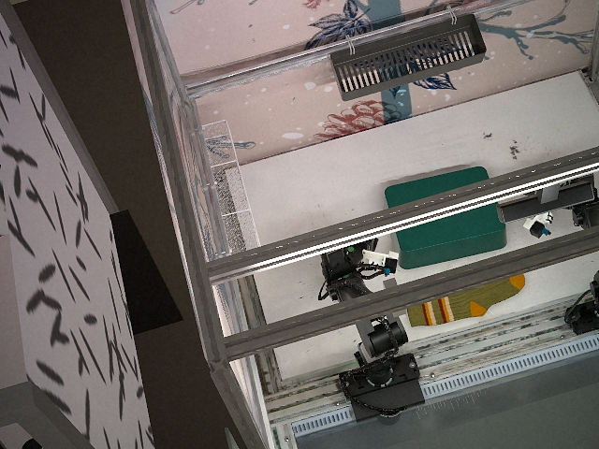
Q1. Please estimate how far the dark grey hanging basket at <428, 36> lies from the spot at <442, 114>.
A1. About 37 cm.

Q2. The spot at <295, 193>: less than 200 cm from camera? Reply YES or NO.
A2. NO.

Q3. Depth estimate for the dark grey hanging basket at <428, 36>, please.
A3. About 262 cm.

